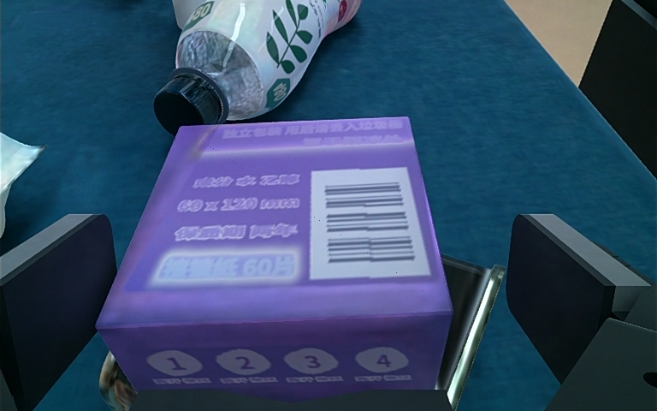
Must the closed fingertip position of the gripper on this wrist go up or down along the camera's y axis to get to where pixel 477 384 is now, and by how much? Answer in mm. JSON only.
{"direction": "down", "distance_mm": 56}

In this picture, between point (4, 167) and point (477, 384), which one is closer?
point (477, 384)

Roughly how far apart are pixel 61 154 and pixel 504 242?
23.7 centimetres

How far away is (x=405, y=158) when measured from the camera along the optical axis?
0.13 metres

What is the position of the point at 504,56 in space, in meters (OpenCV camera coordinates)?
(0.122, -0.103, 0.362)

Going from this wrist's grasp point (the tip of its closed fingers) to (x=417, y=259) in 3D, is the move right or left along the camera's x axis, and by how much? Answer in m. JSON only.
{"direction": "right", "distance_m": 0.022}

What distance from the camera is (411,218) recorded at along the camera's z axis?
11.8cm

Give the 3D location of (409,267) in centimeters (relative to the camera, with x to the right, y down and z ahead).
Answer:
(1.7, 1.3, 10.8)

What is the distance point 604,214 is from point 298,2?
0.648 feet

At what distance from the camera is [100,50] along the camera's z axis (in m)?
0.37

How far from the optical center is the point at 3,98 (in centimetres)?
32.4

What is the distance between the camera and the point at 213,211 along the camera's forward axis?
4.84 inches

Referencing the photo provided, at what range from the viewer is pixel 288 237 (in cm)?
11.5

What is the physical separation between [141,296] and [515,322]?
0.16 metres

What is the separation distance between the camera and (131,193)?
0.862 ft

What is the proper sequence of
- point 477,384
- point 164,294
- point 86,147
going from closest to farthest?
1. point 164,294
2. point 477,384
3. point 86,147

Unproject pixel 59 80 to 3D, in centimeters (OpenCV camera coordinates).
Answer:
(-17.6, -8.2, 33.9)

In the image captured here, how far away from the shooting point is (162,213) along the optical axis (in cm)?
12.3

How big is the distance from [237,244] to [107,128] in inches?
8.76

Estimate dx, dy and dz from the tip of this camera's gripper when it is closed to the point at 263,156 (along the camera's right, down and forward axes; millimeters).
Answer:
(-13, -23, 20)

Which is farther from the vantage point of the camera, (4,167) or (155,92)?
(155,92)

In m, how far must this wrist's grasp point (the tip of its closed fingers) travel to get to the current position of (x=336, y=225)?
0.007

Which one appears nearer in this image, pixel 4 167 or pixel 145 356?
pixel 145 356

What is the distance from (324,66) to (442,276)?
27.1cm

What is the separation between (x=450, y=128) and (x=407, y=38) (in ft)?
0.36

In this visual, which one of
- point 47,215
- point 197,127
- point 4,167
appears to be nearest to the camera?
point 197,127

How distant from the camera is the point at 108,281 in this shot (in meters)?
0.11
